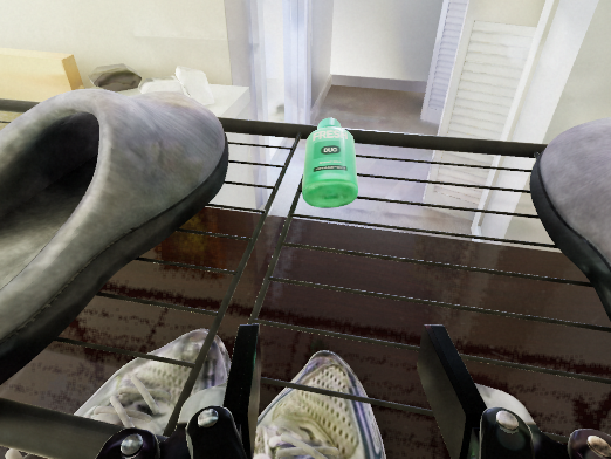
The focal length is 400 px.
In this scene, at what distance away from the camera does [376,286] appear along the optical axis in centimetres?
42.0

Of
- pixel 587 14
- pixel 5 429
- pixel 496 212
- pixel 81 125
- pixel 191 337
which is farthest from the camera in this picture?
pixel 587 14

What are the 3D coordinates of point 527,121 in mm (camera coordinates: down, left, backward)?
(-335, -676, -1222)

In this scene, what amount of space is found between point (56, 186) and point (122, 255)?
9.5cm

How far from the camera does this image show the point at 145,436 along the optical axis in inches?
3.91

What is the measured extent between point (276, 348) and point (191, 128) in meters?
0.206

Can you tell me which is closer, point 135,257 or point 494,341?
point 135,257

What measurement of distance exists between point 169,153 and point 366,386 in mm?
239

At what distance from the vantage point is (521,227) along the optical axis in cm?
127.8

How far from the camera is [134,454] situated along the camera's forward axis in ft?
0.312

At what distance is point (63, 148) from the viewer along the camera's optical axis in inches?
10.17

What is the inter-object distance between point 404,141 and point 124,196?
24.7cm

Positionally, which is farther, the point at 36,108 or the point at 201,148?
the point at 201,148

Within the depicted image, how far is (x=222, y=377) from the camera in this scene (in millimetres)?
292

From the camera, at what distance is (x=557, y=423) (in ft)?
1.048

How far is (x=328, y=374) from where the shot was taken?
0.283 meters

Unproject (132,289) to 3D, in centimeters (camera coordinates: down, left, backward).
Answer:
(6.0, 17.7, -41.2)

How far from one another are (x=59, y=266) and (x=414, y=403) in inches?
10.77

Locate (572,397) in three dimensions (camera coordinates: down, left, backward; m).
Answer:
(0.131, -0.210, -0.335)

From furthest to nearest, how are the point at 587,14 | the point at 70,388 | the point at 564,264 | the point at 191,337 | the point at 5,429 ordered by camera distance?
the point at 587,14, the point at 564,264, the point at 70,388, the point at 191,337, the point at 5,429

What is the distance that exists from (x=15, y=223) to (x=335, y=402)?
0.739 feet

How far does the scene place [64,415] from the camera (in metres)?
0.169
